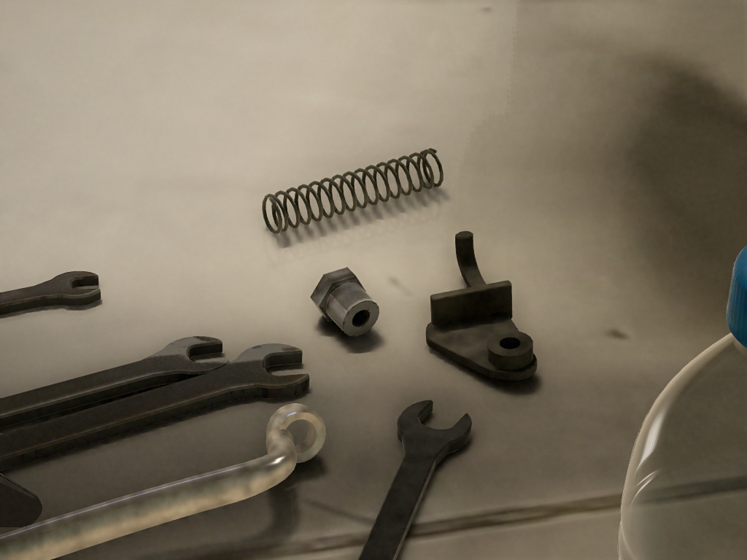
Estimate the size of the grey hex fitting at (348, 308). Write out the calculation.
Real span ~ 2.1 cm
Edges: (323, 274), (366, 331)
Span in the image = sqrt((366 - 323)**2 + (331 - 274)**2) = 71 px
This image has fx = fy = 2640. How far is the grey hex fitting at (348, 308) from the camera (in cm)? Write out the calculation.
Distance = focal length * real span / span in the image = 2640 * 2.1 / 71 = 78.1 cm
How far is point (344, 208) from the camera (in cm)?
80.5
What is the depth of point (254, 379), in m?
0.729
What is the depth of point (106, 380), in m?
0.726
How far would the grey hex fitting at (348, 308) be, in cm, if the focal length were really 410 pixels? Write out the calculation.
Distance = focal length * real span / span in the image = 410 * 2.1 / 71 = 12.1 cm
